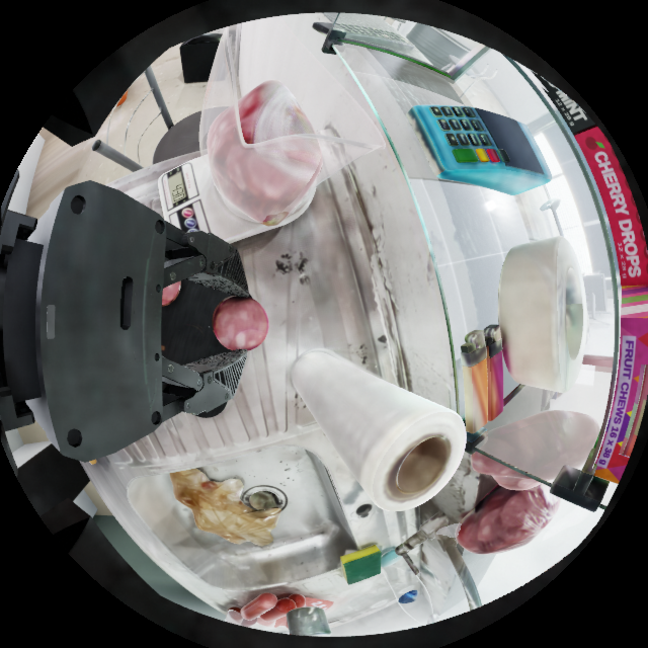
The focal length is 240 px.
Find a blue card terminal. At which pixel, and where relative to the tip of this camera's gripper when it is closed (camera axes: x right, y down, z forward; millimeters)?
[461, 149], offset (177, -134, -77)

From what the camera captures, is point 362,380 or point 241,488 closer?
point 362,380

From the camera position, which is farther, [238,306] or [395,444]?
[238,306]

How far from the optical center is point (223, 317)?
18.7cm

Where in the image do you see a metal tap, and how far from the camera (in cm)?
[438, 522], 23.8 cm

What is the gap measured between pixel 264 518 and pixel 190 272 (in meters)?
0.528

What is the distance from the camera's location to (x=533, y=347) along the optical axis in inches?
5.22

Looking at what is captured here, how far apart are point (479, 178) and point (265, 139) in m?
0.177

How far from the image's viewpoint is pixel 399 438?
0.300 feet

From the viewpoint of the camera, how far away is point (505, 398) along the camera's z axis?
0.566ft

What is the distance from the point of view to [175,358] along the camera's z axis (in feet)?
0.813

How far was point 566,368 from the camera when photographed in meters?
0.121

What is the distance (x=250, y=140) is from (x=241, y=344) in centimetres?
17.4

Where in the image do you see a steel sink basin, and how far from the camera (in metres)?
(211, 557), 0.315 metres

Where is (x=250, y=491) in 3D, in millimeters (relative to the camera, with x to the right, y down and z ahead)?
(-151, 346, 387)

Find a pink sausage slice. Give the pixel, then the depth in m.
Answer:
(246, 328), 0.196 m

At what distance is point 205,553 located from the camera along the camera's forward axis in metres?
0.308

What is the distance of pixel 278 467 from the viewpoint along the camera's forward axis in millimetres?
402

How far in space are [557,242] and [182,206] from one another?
0.391 metres

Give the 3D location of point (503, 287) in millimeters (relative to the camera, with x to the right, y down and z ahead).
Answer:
(152, -31, 159)

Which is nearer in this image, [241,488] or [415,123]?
[415,123]
